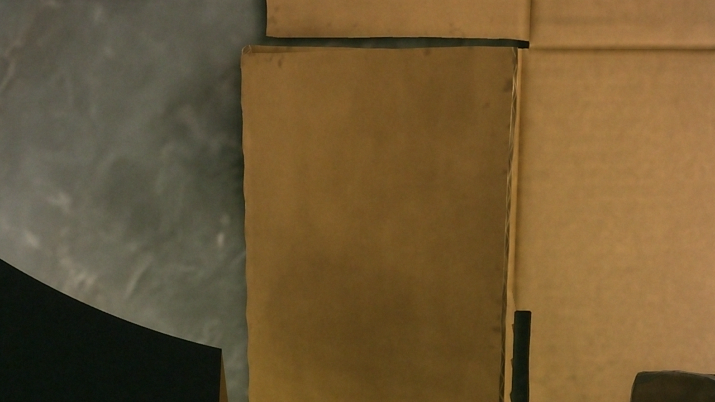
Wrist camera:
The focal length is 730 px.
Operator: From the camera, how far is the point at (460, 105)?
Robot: approximately 11.3 cm
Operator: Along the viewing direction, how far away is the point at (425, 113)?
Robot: approximately 11.7 cm
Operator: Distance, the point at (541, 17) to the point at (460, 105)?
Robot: approximately 5.8 cm
